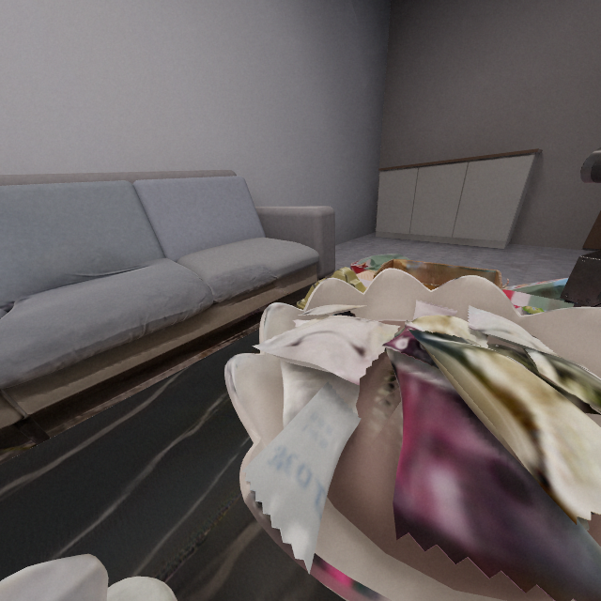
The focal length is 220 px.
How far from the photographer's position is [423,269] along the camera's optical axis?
1.965 ft

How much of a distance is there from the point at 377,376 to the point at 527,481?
6.8 cm

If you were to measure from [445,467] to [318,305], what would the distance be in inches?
5.41

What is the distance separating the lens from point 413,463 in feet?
0.23

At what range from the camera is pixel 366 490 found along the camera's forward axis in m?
0.09

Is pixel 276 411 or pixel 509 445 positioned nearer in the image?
pixel 509 445

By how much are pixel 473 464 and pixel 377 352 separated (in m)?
0.07

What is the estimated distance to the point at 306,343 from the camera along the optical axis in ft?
0.38

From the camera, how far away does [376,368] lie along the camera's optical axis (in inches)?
5.24

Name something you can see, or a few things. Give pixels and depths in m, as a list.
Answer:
- green cream packet [583, 381]: 0.099 m
- tall white packet [299, 495]: 0.058 m
- large white packet [331, 349]: 0.112 m

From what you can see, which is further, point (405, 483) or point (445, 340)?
point (445, 340)

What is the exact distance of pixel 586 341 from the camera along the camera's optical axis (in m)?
0.13

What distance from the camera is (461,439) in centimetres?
7.4

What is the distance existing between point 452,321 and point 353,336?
68 mm

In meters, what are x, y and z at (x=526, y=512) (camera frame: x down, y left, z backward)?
(0.055, -0.059, -0.058)

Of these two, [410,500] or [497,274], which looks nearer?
[410,500]

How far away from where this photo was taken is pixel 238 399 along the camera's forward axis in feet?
0.32

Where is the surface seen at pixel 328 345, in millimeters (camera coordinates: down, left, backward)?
(23, -14, -115)
